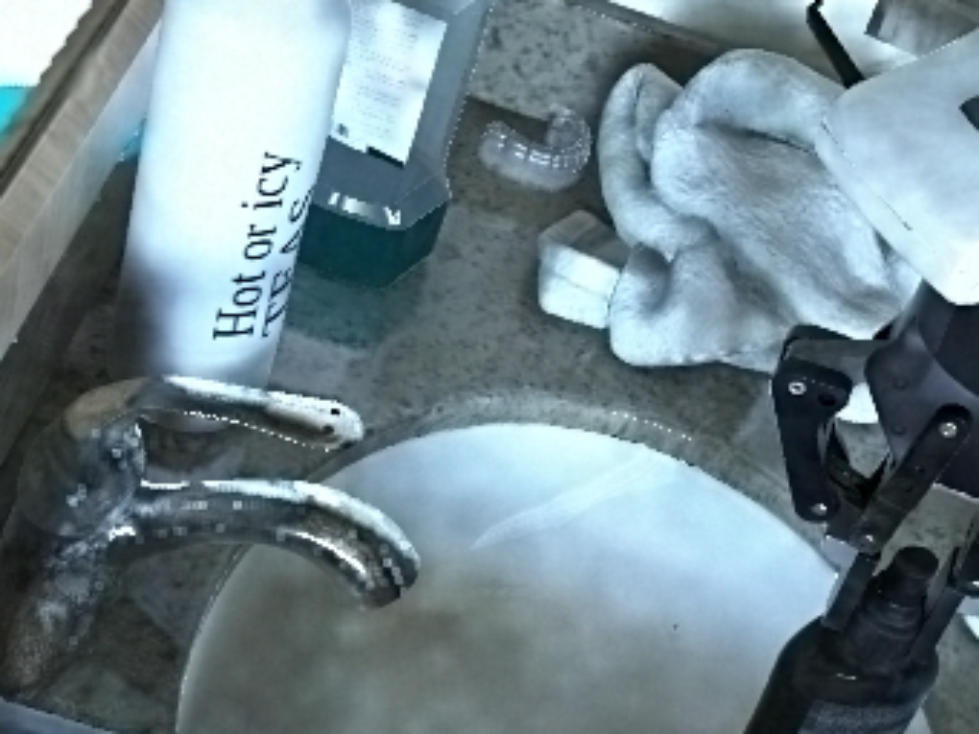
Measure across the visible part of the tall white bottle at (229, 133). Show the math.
Physical size ≈ 7.1 cm
Edge pixels: (146, 120), (323, 149)
Apparent size = √((323 − 146)² + (149 − 120)²) = 179 px
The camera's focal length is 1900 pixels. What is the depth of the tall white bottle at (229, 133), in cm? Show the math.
Depth = focal length × physical size / apparent size = 1900 × 7.1 / 179 = 75.4 cm
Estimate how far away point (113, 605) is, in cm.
79.3
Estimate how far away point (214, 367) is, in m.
0.832
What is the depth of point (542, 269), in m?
0.993
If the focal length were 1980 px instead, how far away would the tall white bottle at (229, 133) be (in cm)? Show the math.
Depth = focal length × physical size / apparent size = 1980 × 7.1 / 179 = 78.5 cm
